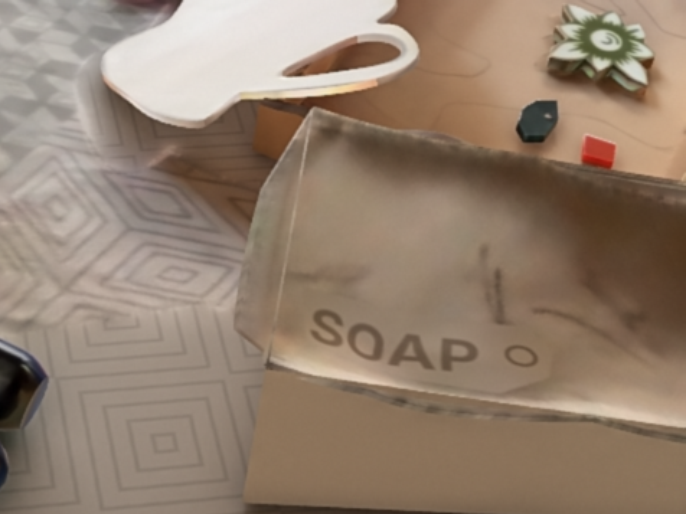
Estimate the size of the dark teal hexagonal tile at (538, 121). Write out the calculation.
Real size ≈ 2.0 cm
Endpoints: (517, 121), (557, 121)
Size in the image = 557 - 517 = 40 px
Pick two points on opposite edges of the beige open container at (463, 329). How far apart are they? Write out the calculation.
Real size ≈ 14.5 cm
Endpoints: (455, 512), (472, 145)
Size in the image = √((472 - 455)² + (512 - 145)²) = 367 px
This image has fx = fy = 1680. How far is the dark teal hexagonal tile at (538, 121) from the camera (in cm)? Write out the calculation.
Distance from the camera = focal length · real size / size in the image = 1680 · 2.0 / 40 = 84.0 cm
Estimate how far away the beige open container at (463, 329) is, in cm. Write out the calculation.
Distance from the camera = focal length · real size / size in the image = 1680 · 14.5 / 367 = 66.4 cm
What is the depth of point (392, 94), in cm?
82.3
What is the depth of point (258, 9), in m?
0.835
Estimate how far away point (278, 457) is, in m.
0.631
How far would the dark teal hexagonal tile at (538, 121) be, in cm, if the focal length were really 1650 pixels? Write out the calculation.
Distance from the camera = focal length · real size / size in the image = 1650 · 2.0 / 40 = 82.5 cm
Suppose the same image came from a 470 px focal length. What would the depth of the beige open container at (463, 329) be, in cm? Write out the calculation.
Distance from the camera = focal length · real size / size in the image = 470 · 14.5 / 367 = 18.6 cm
